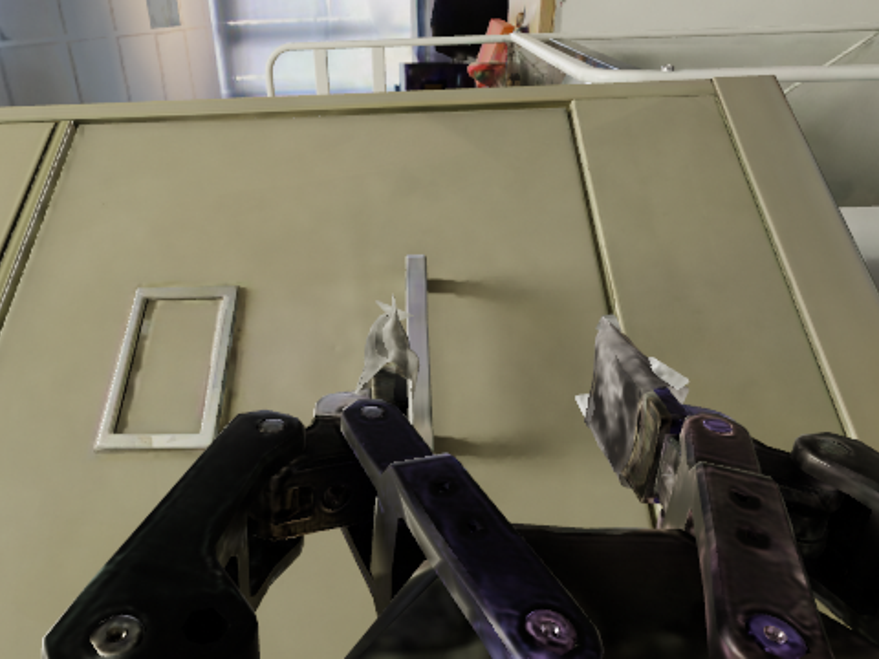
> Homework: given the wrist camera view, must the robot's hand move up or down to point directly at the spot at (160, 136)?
up
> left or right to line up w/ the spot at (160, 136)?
left
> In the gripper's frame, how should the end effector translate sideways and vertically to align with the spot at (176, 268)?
5.4 inches to the left / 1.1 inches down
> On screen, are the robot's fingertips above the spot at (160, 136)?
no
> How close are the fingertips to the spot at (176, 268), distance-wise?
8.7 inches
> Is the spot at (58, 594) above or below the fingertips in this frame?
below
